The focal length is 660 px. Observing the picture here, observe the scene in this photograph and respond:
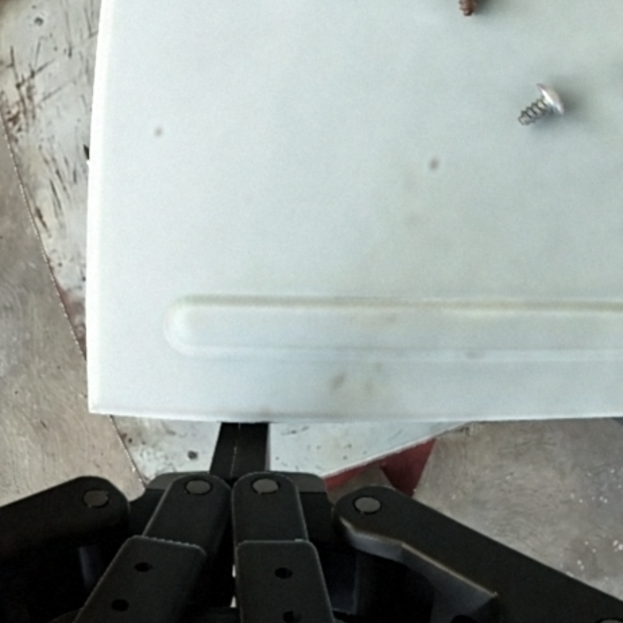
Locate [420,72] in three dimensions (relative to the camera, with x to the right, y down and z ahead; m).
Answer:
(0.023, -0.050, 0.130)

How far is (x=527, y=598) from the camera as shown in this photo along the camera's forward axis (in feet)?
0.280

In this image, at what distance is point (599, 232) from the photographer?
134 millimetres

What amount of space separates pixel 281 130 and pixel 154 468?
399mm

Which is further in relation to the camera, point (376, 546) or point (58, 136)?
point (58, 136)

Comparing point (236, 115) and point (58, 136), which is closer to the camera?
point (236, 115)

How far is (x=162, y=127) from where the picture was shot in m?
0.132

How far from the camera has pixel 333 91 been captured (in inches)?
5.14

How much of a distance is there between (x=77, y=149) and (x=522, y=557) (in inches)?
16.95

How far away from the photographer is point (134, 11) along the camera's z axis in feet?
0.424

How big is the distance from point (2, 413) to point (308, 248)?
1.369 m

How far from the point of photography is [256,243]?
0.134 metres

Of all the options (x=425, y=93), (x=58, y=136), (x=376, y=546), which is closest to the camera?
(x=376, y=546)

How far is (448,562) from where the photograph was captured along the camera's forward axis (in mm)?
95

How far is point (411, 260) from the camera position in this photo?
13.5 centimetres

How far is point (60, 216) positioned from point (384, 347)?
37.6 centimetres

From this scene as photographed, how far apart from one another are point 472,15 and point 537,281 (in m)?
0.059

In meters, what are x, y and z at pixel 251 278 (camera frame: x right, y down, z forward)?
(-0.012, -0.007, 0.135)

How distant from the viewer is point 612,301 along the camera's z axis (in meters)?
0.136

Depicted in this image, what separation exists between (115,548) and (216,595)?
23 millimetres

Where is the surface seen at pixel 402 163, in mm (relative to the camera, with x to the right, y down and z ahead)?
(19, -30, 132)

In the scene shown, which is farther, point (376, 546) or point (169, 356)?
point (169, 356)

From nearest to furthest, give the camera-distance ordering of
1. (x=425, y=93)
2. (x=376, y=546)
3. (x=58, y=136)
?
(x=376, y=546), (x=425, y=93), (x=58, y=136)
